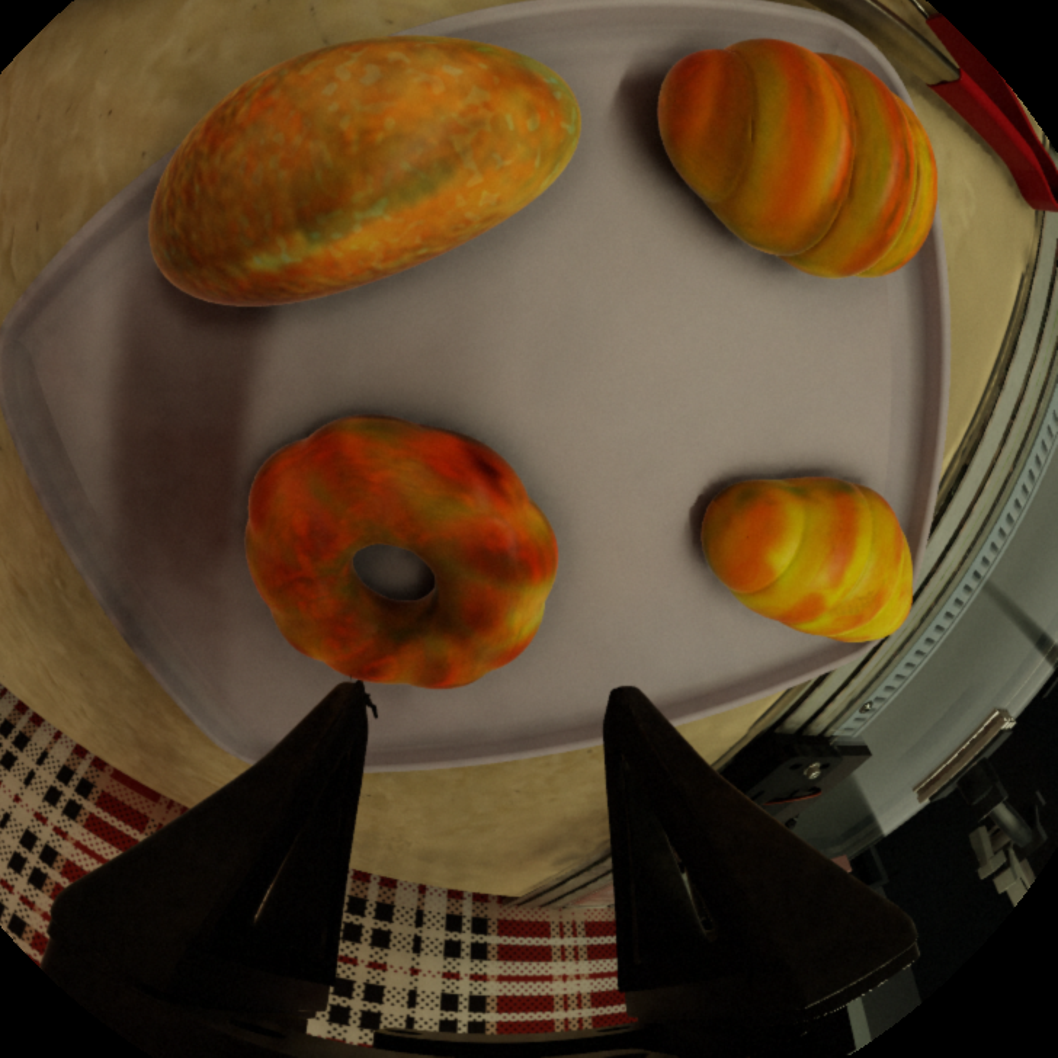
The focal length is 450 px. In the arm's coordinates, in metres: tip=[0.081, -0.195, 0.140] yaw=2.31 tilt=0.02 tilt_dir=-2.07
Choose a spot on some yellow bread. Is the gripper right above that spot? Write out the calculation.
Yellow bread: pixel (829, 528)
Spot straight below the gripper: (492, 593)
Gap right in the picture ≈ 0.105 m
Gap up in the picture ≈ 0.028 m
Picture right, in the arm's axes = (cos(yaw), sin(yaw)) = (cos(2.31), sin(2.31)) = (-0.674, 0.739)
Picture up, in the arm's axes = (-sin(yaw), cos(yaw)) = (-0.739, -0.674)
Move = gap right × picture right + gap up × picture up = 0.105 × (-0.674, 0.739) + 0.028 × (-0.739, -0.674) = (-0.091, 0.059) m
Target = tip + move = (0.081, -0.195) + (-0.091, 0.059) = (-0.010, -0.136) m
Distance to move = √((-0.091)² + 0.059²) = 0.108 m
Lined up (within 0.02 m)? 0.108 ≥ 0.02, so no
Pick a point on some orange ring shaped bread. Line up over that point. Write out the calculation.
Orange ring shaped bread: pixel (410, 502)
Spot straight below the gripper: (492, 593)
Gap right in the picture ≈ -0.023 m
Gap up in the picture ≈ 0.030 m
Picture right, in the arm's axes = (cos(yaw), sin(yaw)) = (cos(2.31), sin(2.31)) = (-0.674, 0.739)
Picture up, in the arm's axes = (-sin(yaw), cos(yaw)) = (-0.739, -0.674)
Move = gap right × picture right + gap up × picture up = -0.023 × (-0.674, 0.739) + 0.030 × (-0.739, -0.674) = (-0.007, -0.037) m
Target = tip + move = (0.081, -0.195) + (-0.007, -0.037) = (0.074, -0.232) m
Distance to move = √((-0.007)² + (-0.037)²) = 0.038 m
Already lined up (within 0.02 m)? 0.038 ≥ 0.02, so no
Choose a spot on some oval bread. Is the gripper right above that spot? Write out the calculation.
Oval bread: pixel (259, 230)
Spot straight below the gripper: (492, 593)
Gap right in the picture ≈ -0.049 m
Gap up in the picture ≈ 0.099 m
Picture right, in the arm's axes = (cos(yaw), sin(yaw)) = (cos(2.31), sin(2.31)) = (-0.674, 0.739)
Picture up, in the arm's axes = (-sin(yaw), cos(yaw)) = (-0.739, -0.674)
Move = gap right × picture right + gap up × picture up = -0.049 × (-0.674, 0.739) + 0.099 × (-0.739, -0.674) = (-0.040, -0.103) m
Target = tip + move = (0.081, -0.195) + (-0.040, -0.103) = (0.041, -0.298) m
Distance to move = √((-0.040)² + (-0.103)²) = 0.110 m
Lined up (within 0.02 m)? 0.110 ≥ 0.02, so no
